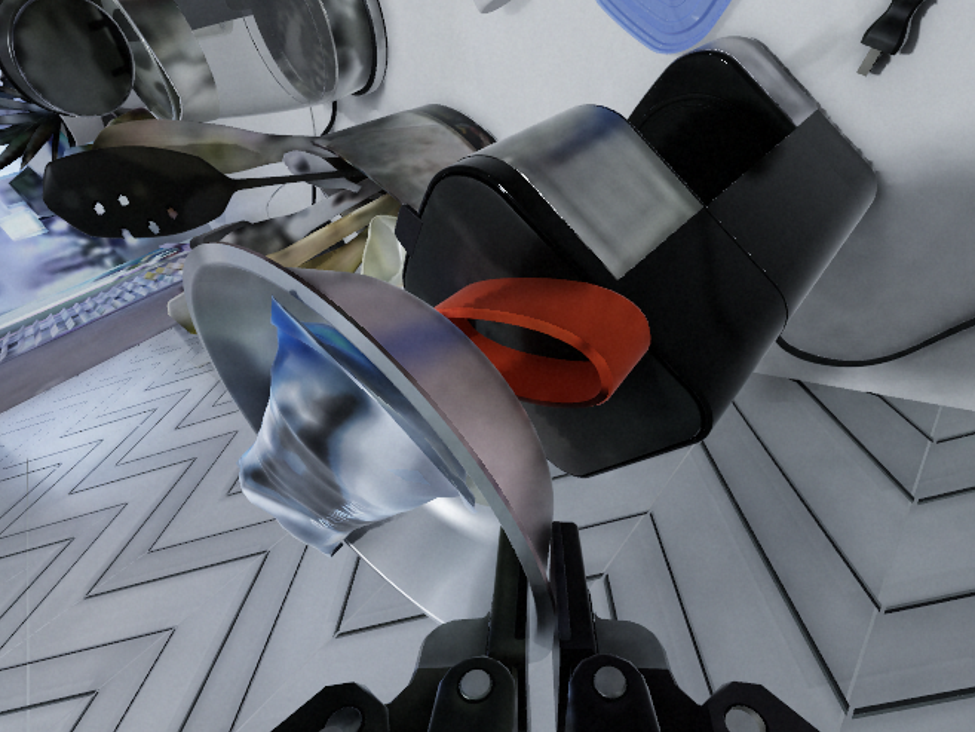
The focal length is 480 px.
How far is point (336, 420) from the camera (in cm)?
9.4
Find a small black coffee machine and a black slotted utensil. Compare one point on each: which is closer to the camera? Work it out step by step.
Small black coffee machine: at (776, 181), depth ≈ 26.1 cm
Black slotted utensil: at (80, 180), depth ≈ 37.0 cm
Depths: 26.1 < 37.0
Closer to the camera: small black coffee machine
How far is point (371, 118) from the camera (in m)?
0.63
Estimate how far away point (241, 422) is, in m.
0.72
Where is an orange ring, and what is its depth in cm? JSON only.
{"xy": [575, 312], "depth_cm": 17.1}
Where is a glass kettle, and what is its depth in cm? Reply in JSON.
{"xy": [214, 23], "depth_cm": 42.4}
